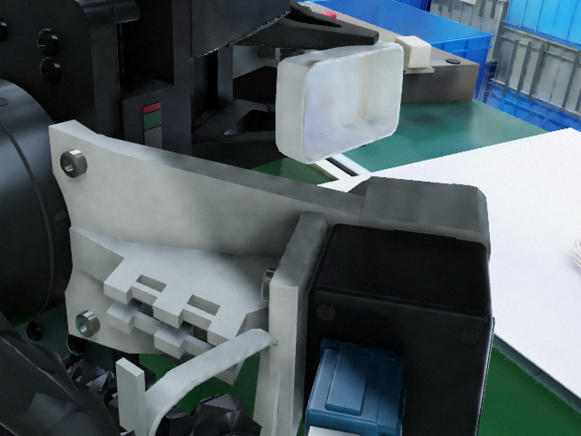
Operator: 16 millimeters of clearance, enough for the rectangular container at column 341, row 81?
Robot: No
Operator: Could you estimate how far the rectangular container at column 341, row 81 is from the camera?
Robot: Approximately 280 millimeters
